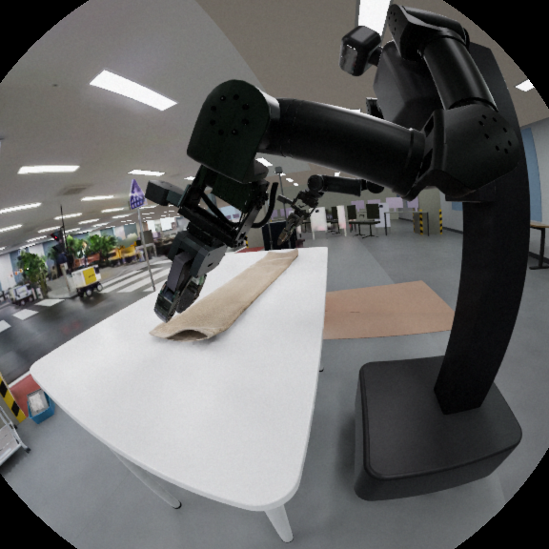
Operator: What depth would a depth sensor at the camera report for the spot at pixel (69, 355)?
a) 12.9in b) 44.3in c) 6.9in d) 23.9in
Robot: a
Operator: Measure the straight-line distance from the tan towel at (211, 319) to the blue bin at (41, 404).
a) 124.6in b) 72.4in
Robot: b
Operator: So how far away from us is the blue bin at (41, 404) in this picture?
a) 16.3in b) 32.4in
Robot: b
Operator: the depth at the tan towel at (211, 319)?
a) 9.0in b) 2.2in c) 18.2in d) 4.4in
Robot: c
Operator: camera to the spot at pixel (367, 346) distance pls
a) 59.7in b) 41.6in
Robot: a
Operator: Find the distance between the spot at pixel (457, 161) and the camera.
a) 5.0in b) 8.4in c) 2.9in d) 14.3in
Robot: a
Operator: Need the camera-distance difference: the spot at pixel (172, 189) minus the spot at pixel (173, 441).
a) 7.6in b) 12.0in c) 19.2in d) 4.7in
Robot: d
